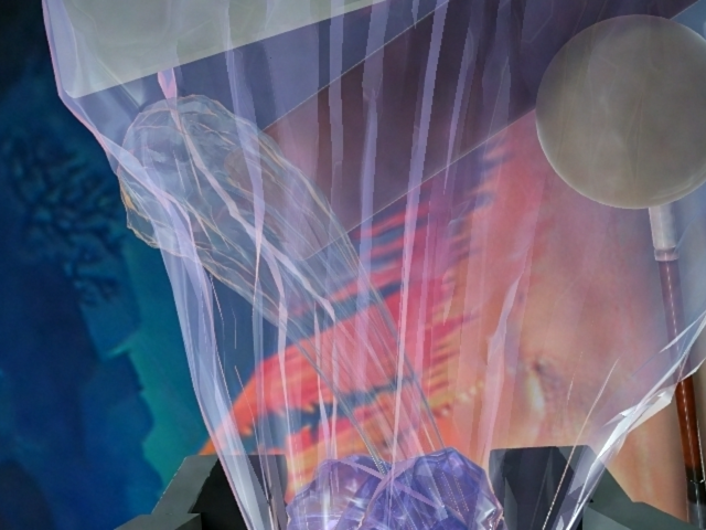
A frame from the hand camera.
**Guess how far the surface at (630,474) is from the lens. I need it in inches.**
10.5

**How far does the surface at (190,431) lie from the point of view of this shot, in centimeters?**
26.9

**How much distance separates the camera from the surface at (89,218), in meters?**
0.251

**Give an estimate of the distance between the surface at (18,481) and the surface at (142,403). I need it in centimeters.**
7.2

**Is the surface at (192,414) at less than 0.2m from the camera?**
No.

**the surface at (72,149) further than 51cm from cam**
No.

